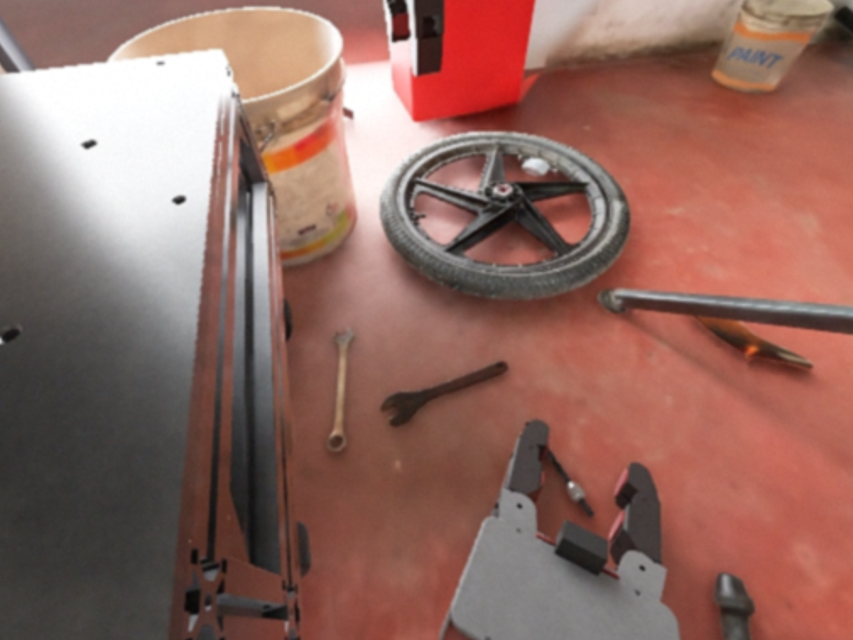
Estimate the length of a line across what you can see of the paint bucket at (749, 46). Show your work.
Physical size: about 19.1 cm
Opposite edges: (738, 16), (797, 58)
Size in the image = sqrt((797 - 738)^2 + (58 - 16)^2) = 72 px
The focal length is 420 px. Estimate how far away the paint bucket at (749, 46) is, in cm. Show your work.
Depth = focal length * physical size / size in the image = 420 * 19.1 / 72 = 111.4 cm
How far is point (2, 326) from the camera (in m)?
0.22
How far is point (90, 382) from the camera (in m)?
0.20
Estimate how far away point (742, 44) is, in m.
1.13
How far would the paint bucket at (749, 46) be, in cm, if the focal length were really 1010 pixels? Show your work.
Depth = focal length * physical size / size in the image = 1010 * 19.1 / 72 = 267.9 cm
